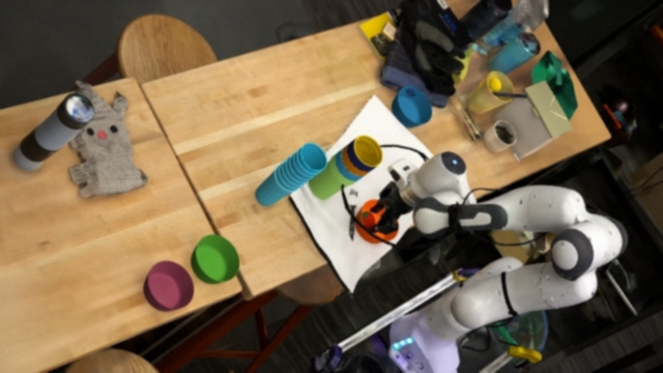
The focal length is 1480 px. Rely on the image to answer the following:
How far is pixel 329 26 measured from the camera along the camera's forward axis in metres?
5.646

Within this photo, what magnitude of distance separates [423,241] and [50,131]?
224.6 centimetres

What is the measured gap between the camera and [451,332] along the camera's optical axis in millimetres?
3673

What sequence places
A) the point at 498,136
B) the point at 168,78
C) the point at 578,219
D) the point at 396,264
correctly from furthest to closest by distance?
1. the point at 396,264
2. the point at 498,136
3. the point at 168,78
4. the point at 578,219

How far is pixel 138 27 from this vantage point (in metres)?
4.186

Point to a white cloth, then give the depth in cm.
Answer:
(316, 214), 378.5 cm

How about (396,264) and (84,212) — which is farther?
(396,264)

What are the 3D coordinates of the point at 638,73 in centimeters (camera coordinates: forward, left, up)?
(528.0, -109.9, 40.6)

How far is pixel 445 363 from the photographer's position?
12.340 ft

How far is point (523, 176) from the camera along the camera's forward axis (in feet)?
14.137

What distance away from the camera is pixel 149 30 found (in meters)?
4.205

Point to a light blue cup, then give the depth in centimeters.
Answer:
[317, 161], 358.8 centimeters

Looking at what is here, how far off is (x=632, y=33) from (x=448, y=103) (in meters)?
0.883

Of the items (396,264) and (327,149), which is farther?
(396,264)

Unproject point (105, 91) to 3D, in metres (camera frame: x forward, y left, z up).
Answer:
(3.575, 0.549, 0.230)

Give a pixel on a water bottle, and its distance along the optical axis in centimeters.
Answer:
(27, 155), 329.9 centimeters

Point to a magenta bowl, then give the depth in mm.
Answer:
(161,291), 3410 mm

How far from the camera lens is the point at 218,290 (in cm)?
351.1

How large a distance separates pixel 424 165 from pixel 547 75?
36.82 inches

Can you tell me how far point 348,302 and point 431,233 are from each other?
1589mm

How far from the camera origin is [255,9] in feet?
17.882
